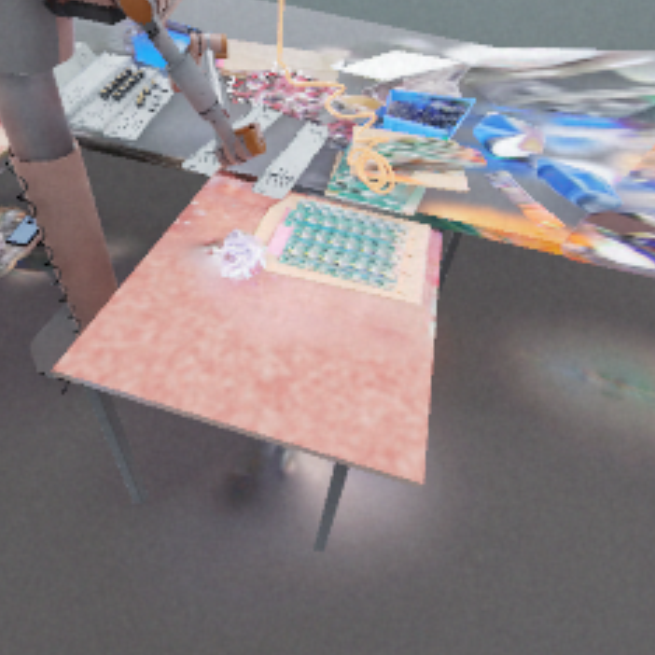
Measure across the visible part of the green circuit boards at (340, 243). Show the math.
Actual size ≈ 33.9 cm
Edge pixels: (288, 230), (402, 259)
Apparent size = sqrt((402 - 288)^2 + (259 - 230)^2) = 118 px
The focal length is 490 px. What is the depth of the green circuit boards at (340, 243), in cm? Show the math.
Distance from the camera = focal length * actual size / apparent size = 490 * 33.9 / 118 = 140.8 cm
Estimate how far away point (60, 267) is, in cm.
157.7
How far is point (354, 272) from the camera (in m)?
1.314
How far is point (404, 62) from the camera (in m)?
2.263
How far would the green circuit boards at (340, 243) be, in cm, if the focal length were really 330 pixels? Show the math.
Distance from the camera = focal length * actual size / apparent size = 330 * 33.9 / 118 = 94.8 cm
